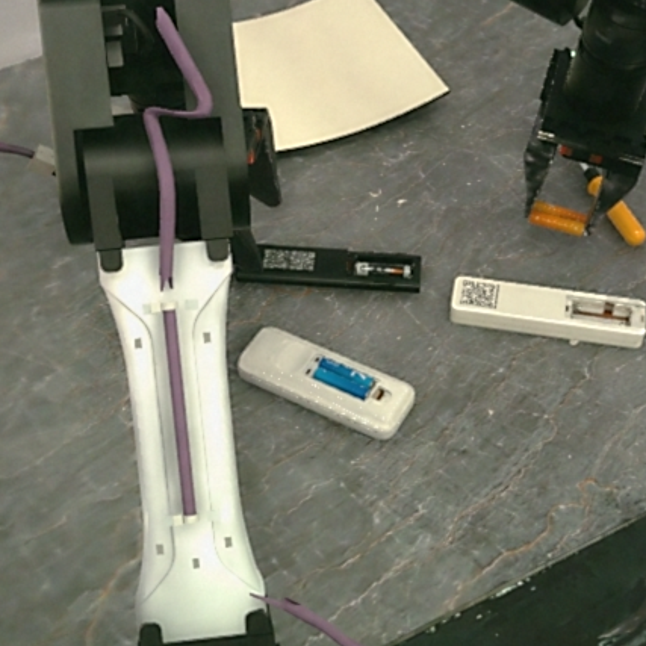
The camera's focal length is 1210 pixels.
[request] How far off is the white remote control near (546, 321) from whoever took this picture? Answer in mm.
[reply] approx. 940 mm
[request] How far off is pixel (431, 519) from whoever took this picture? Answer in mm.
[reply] approx. 844 mm
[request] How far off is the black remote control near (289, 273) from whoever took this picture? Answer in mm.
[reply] approx. 979 mm
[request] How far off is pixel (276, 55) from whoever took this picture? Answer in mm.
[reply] approx. 1178 mm
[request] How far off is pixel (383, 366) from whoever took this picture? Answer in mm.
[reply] approx. 934 mm
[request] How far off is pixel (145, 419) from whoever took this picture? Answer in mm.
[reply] approx. 585 mm
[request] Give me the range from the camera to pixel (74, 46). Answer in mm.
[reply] approx. 566 mm
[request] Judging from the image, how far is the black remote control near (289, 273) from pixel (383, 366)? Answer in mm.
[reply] approx. 114 mm
